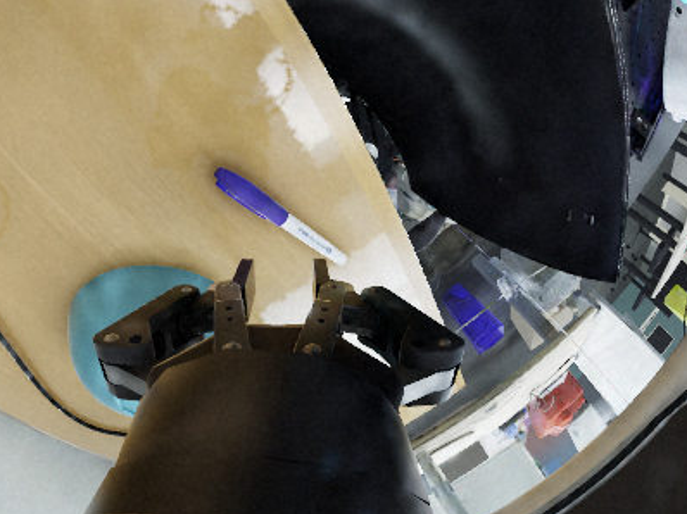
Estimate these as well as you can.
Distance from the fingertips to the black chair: 225 millimeters.
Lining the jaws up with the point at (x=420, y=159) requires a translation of 181 millimeters to the right and 50 millimeters up.
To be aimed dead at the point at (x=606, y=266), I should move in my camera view down.
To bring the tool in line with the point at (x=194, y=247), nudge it left.
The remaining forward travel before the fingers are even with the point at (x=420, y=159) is 281 millimeters.
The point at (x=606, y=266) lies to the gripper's right.
